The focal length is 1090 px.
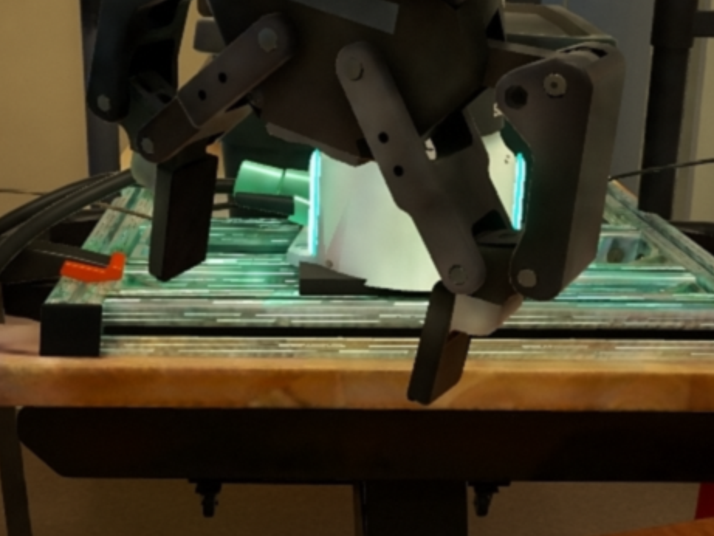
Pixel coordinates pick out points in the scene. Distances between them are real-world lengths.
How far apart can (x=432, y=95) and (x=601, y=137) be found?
0.041 metres

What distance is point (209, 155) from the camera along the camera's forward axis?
332mm

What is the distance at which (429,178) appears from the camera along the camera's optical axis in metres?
0.267

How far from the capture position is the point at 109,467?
756 mm

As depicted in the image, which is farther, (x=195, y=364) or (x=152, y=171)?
(x=195, y=364)

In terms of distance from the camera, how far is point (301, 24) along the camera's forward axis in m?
0.277

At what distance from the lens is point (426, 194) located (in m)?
0.267

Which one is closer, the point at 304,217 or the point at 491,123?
the point at 491,123

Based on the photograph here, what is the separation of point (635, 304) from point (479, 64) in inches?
21.15

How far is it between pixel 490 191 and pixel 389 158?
0.034 metres

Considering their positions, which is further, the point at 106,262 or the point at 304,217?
the point at 304,217

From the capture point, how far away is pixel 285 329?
751mm

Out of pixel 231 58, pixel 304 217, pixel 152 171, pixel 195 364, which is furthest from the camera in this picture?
pixel 304 217

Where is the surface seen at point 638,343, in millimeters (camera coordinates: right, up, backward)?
(196, -52, -763)

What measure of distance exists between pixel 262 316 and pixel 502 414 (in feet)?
0.592

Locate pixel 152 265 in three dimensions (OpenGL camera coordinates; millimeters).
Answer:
(-62, 1, -332)

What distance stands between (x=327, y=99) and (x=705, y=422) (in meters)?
0.577

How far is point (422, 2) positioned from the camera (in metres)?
0.258

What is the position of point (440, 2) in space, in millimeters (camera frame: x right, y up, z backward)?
(20, 62, -255)

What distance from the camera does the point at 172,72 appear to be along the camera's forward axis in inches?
13.02

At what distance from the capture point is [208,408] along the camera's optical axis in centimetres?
74.8

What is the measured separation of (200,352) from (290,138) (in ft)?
1.552

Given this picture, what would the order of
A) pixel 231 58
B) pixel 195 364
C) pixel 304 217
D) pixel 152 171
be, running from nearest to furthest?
1. pixel 231 58
2. pixel 152 171
3. pixel 195 364
4. pixel 304 217
